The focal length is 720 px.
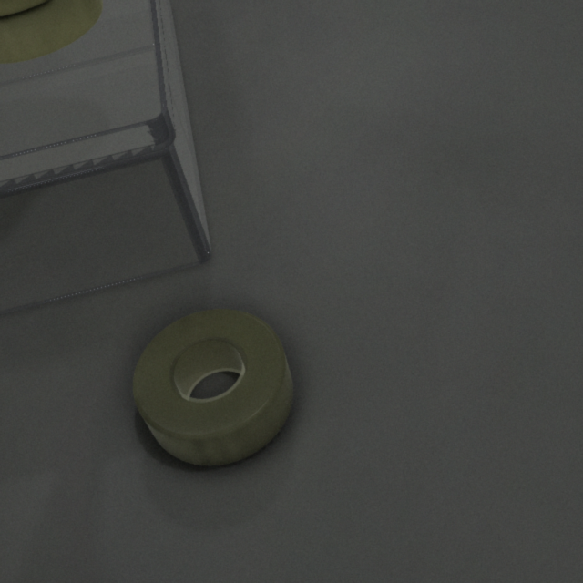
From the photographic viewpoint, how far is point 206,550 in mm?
200

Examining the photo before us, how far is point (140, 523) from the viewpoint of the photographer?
208 millimetres

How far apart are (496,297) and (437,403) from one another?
46 mm

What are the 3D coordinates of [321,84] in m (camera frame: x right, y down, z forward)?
(0.014, -0.097, 0.335)

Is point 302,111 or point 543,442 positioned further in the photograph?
point 302,111

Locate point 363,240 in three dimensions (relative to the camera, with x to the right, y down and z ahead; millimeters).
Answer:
(27, -19, 267)

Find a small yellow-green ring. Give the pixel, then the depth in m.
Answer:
(179, 363), 0.223 m

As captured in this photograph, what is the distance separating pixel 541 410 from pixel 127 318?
144 mm

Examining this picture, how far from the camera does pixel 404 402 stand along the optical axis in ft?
0.72

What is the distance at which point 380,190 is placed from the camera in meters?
0.28

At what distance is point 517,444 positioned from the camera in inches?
8.10

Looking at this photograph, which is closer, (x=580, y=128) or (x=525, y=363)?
(x=525, y=363)

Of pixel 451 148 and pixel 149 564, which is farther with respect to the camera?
pixel 451 148

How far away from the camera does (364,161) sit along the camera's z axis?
295 millimetres

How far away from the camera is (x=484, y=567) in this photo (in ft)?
0.61

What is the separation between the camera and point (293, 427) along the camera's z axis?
0.723 ft

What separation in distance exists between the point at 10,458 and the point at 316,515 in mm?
101

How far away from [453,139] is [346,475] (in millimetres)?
153
